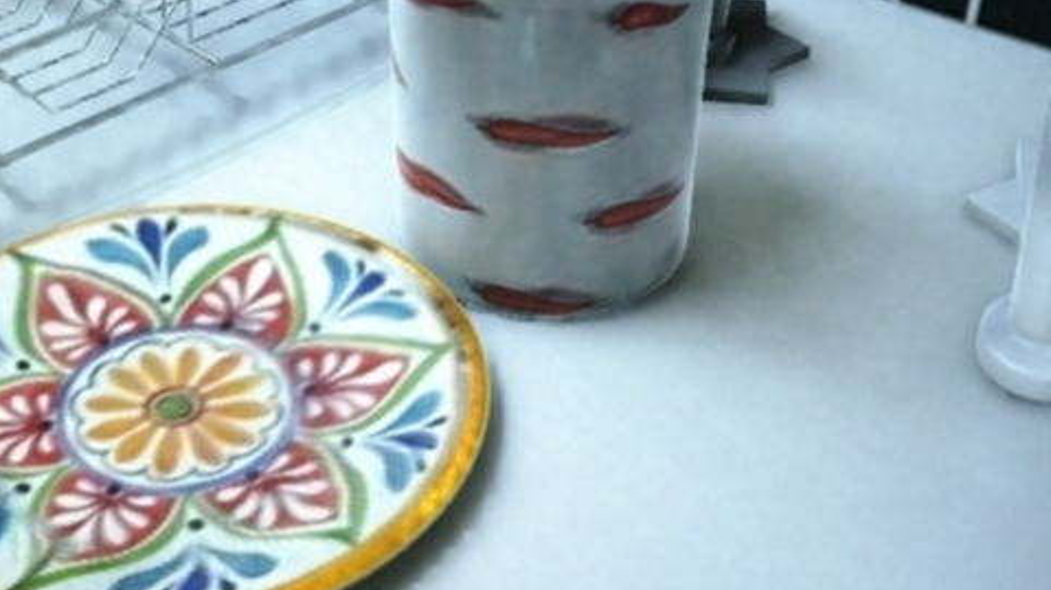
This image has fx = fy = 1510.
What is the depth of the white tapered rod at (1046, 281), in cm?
60.6
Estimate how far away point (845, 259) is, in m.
0.691
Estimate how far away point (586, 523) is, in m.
0.568
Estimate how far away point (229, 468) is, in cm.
59.7
